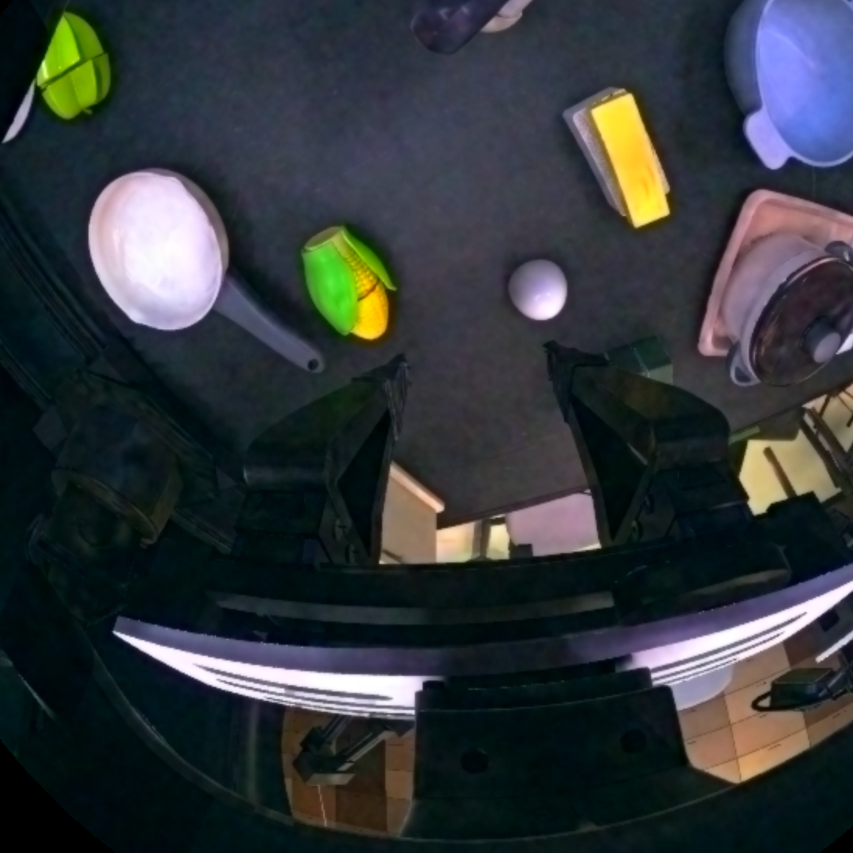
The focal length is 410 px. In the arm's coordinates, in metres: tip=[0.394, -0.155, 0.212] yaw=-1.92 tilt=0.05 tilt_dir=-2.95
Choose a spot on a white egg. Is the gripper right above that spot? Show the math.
White egg: pixel (529, 285)
Where the gripper would land: (461, 235)
Gap right in the picture ≈ 0.040 m
Gap up in the picture ≈ -0.027 m
Picture right, in the arm's axes = (cos(yaw), sin(yaw)) = (cos(-1.92), sin(-1.92)) = (-0.342, -0.940)
Picture up, in the arm's axes = (-sin(yaw), cos(yaw)) = (0.940, -0.342)
Move = gap right × picture right + gap up × picture up = 0.040 × (-0.342, -0.940) + (-0.027) × (0.940, -0.342) = (-0.039, -0.028) m
New position = tip + move = (0.394, -0.155) + (-0.039, -0.028) = (0.355, -0.183) m
Distance to move = √((-0.039)² + (-0.028)²) = 0.048 m
Lined up (within 0.02 m)? 0.048 ≥ 0.02, so no
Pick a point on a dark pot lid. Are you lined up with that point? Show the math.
Dark pot lid: pixel (797, 351)
Where the gripper would land: (461, 235)
Gap right in the picture ≈ 0.241 m
Gap up in the picture ≈ -0.055 m
Picture right, in the arm's axes = (cos(yaw), sin(yaw)) = (cos(-1.92), sin(-1.92)) = (-0.342, -0.940)
Picture up, in the arm's axes = (-sin(yaw), cos(yaw)) = (0.940, -0.342)
Move = gap right × picture right + gap up × picture up = 0.241 × (-0.342, -0.940) + (-0.055) × (0.940, -0.342) = (-0.134, -0.208) m
New position = tip + move = (0.394, -0.155) + (-0.134, -0.208) = (0.260, -0.363) m
Distance to move = √((-0.134)² + (-0.208)²) = 0.247 m
Lined up (within 0.02 m)? 0.247 ≥ 0.02, so no
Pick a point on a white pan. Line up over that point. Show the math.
White pan: pixel (156, 277)
Where the gripper would land: (461, 235)
Gap right in the picture ≈ -0.231 m
Gap up in the picture ≈ 0.008 m, after correcting for the viewing angle (in raw pixels, the point is below the landing spot)
Picture right, in the arm's axes = (cos(yaw), sin(yaw)) = (cos(-1.92), sin(-1.92)) = (-0.342, -0.940)
Picture up, in the arm's axes = (-sin(yaw), cos(yaw)) = (0.940, -0.342)
Move = gap right × picture right + gap up × picture up = -0.231 × (-0.342, -0.940) + 0.008 × (0.940, -0.342) = (0.087, 0.214) m
New position = tip + move = (0.394, -0.155) + (0.087, 0.214) = (0.481, 0.059) m
Distance to move = √(0.087² + 0.214²) = 0.231 m
Already lined up (within 0.02 m)? 0.231 ≥ 0.02, so no
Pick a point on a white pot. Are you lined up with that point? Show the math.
White pot: pixel (745, 297)
Where the gripper would land: (461, 235)
Gap right in the picture ≈ 0.197 m
Gap up in the picture ≈ -0.028 m
Picture right, in the arm's axes = (cos(yaw), sin(yaw)) = (cos(-1.92), sin(-1.92)) = (-0.342, -0.940)
Picture up, in the arm's axes = (-sin(yaw), cos(yaw)) = (0.940, -0.342)
Move = gap right × picture right + gap up × picture up = 0.197 × (-0.342, -0.940) + (-0.028) × (0.940, -0.342) = (-0.094, -0.176) m
New position = tip + move = (0.394, -0.155) + (-0.094, -0.176) = (0.300, -0.331) m
Distance to move = √((-0.094)² + (-0.176)²) = 0.200 m
Lined up (within 0.02 m)? 0.200 ≥ 0.02, so no
